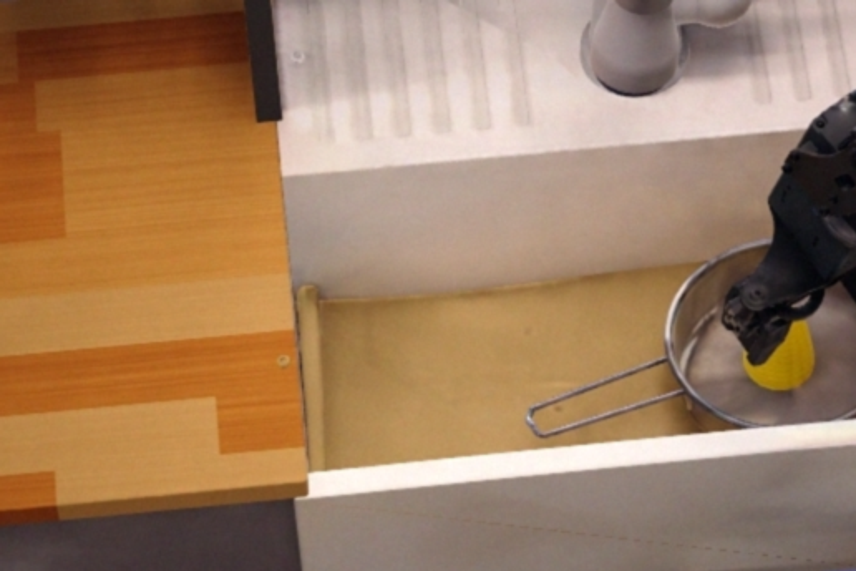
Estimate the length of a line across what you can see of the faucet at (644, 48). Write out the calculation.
Actual span ~ 3.5 cm
Edge pixels: (590, 48), (678, 48)
Span in pixels = 678 - 590 = 88 px
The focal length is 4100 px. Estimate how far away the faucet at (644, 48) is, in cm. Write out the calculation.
Distance from the camera = focal length * actual span / span in pixels = 4100 * 3.5 / 88 = 163.1 cm
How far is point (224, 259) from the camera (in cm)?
177.8
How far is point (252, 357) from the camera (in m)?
1.748
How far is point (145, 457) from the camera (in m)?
1.721
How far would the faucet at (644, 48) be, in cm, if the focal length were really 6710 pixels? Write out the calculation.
Distance from the camera = focal length * actual span / span in pixels = 6710 * 3.5 / 88 = 266.9 cm
